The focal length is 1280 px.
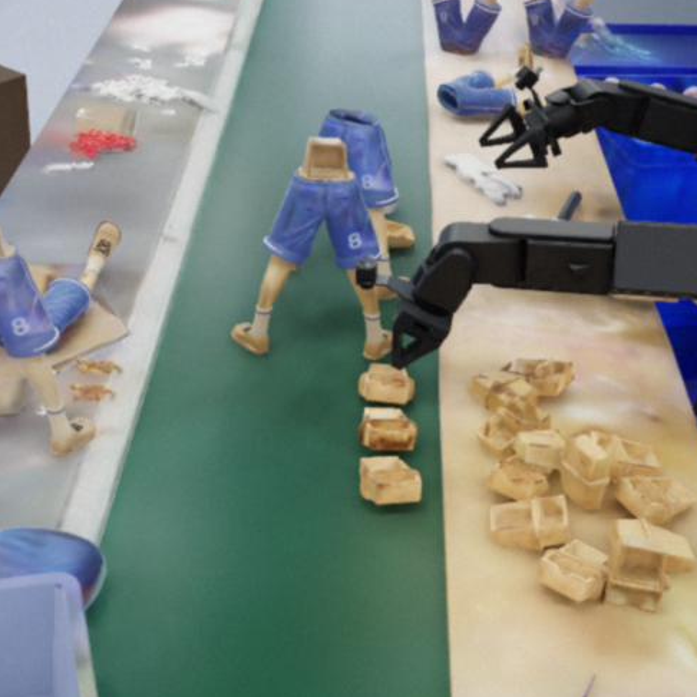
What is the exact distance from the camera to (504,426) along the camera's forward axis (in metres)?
1.645

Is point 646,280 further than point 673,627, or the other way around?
point 646,280

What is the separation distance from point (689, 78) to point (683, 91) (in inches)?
1.31

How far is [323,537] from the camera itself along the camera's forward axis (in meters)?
1.462

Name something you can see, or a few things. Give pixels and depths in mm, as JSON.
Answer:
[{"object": "tan box", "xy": [666, 494], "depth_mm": 1556}, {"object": "upturned doll legs", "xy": [468, 33], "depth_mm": 2895}]

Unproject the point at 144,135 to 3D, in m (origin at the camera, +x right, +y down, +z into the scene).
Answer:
(-0.385, -0.401, 2.410)

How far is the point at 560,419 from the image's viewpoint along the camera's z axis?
1.685 metres

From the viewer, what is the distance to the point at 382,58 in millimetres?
2897

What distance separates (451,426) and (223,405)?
299 millimetres

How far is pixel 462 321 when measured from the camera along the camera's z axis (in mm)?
1885

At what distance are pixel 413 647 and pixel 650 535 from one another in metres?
0.307

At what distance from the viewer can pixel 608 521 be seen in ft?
4.950

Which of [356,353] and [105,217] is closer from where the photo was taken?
[356,353]

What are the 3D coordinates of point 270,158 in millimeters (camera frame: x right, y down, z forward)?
(-145, -352, 2374)

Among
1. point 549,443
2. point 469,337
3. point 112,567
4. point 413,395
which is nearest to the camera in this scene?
point 112,567

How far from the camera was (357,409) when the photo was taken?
168.9cm

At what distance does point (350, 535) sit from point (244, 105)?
1346 mm

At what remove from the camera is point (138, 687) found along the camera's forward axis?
4.092 ft
